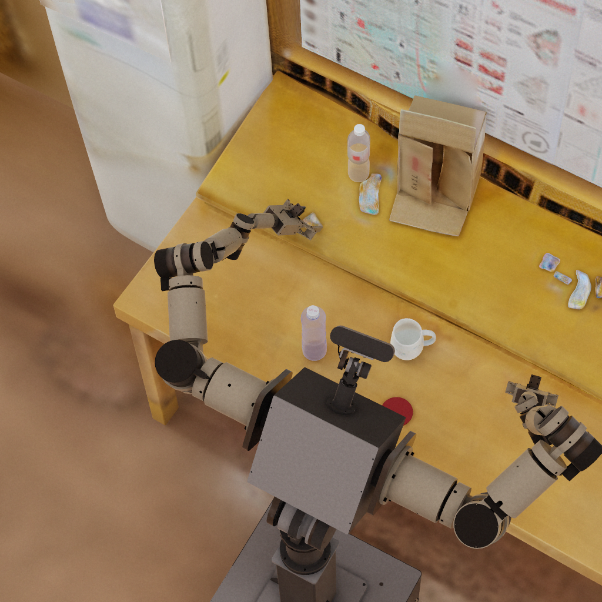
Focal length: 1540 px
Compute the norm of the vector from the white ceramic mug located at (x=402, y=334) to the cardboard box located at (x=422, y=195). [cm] 43 centimeters
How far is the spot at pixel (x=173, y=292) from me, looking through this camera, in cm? 396 centimeters
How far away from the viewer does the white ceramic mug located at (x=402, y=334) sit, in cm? 434 centimeters
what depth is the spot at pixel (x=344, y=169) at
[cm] 458 centimeters
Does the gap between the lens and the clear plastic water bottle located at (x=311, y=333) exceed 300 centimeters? yes
